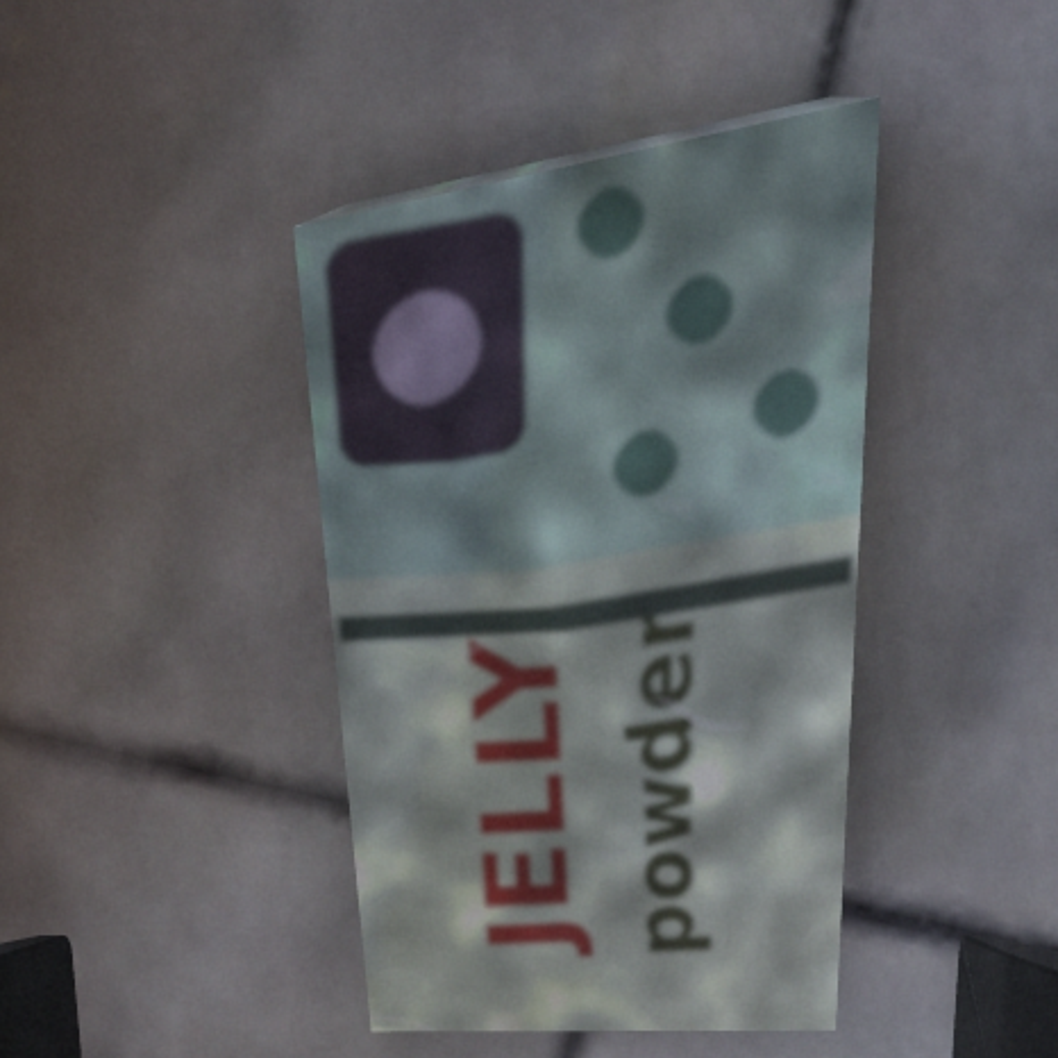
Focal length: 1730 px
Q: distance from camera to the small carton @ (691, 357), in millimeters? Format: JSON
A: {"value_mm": 195}
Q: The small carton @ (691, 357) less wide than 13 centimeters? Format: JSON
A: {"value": true}
